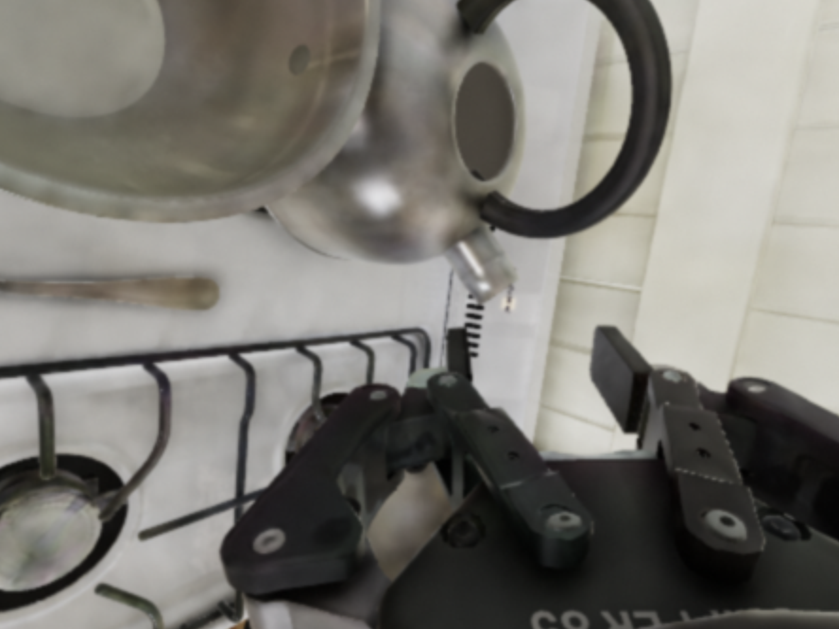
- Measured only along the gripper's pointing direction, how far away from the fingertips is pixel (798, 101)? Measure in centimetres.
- About 29.3 centimetres.
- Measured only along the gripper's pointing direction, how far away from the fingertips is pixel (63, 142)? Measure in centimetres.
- About 7.5 centimetres.
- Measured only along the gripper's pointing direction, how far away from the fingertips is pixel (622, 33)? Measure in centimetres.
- About 8.8 centimetres.
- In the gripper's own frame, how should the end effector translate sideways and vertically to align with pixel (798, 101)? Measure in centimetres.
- Right 28.3 centimetres; up 10.1 centimetres.
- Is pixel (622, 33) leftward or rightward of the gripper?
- Right.
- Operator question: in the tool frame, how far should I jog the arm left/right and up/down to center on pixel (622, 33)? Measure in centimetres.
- Right 5.1 centimetres; up 11.7 centimetres.
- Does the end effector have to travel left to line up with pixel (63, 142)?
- Yes.
